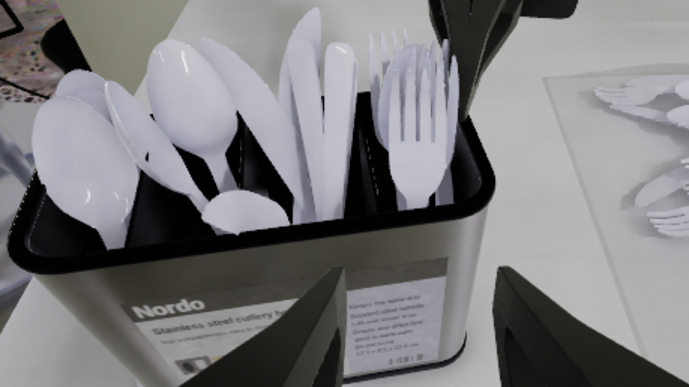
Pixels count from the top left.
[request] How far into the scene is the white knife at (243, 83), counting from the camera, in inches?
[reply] 8.6 inches
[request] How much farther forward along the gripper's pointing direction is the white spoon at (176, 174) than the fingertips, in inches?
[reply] 4.0 inches
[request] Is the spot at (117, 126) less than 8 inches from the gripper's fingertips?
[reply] yes
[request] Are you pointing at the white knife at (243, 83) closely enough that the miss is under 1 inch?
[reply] no
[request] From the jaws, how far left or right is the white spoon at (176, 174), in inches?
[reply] 4.1 inches to the left
